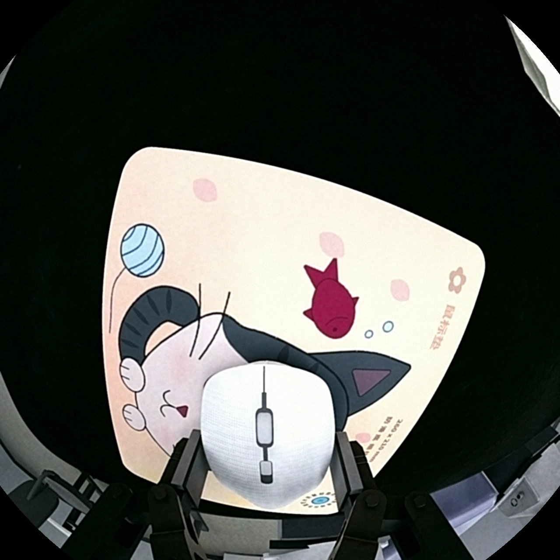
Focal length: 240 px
<question>Can you measure the white wireless mouse at (x=267, y=450) to pixel (x=488, y=223)?</question>
<answer>Approximately 16.8 cm</answer>
<question>What's the camera's distance to the white wireless mouse at (x=267, y=450)?</question>
<answer>Approximately 8.0 cm</answer>
<question>Depth to pixel (x=488, y=223), please.</question>
<answer>Approximately 10.3 cm</answer>
<question>What's the camera's distance to pixel (x=218, y=449)?</question>
<answer>Approximately 8.5 cm</answer>
